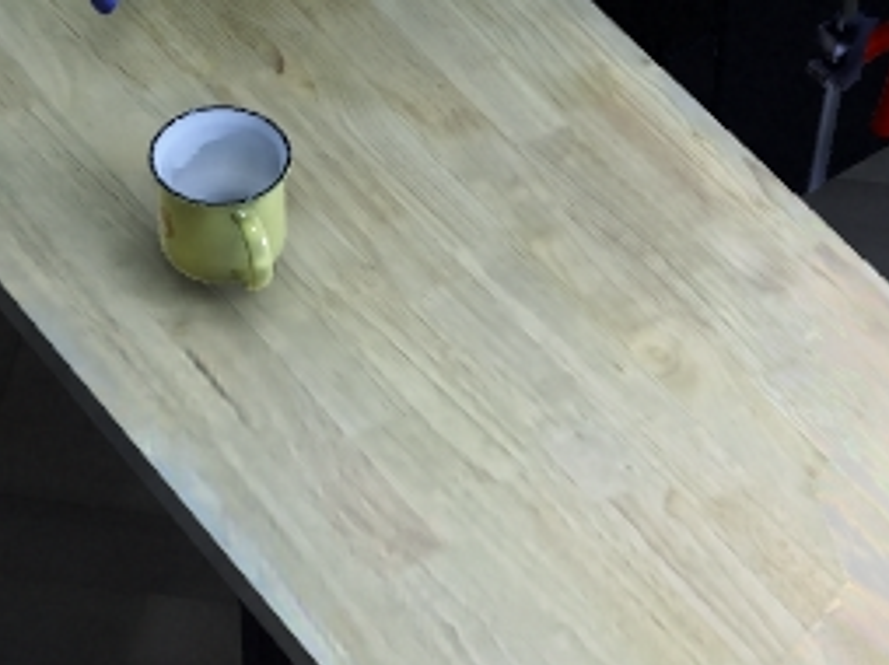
The longest measurement of the yellow mug seen at (232, 243) is around 0.12 m.
The real-world width of the yellow mug seen at (232, 243) is close to 0.08 m.
